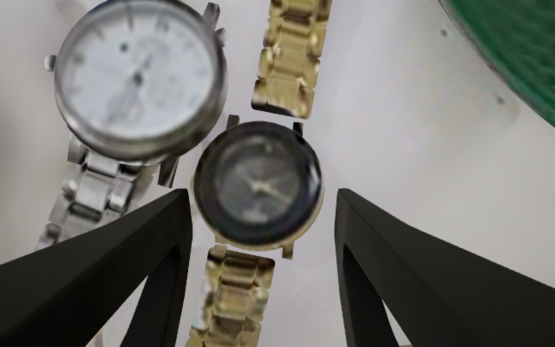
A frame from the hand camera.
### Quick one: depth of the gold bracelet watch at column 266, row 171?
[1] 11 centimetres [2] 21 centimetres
[1] 11 centimetres

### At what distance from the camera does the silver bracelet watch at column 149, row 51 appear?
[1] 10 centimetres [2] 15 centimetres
[1] 10 centimetres

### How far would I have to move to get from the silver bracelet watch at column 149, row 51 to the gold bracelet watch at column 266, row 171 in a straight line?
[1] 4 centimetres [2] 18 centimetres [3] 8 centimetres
[1] 4 centimetres

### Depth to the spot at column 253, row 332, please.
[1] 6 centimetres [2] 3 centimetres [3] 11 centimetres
[3] 11 centimetres

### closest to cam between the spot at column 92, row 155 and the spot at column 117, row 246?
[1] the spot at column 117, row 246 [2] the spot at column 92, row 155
[1] the spot at column 117, row 246

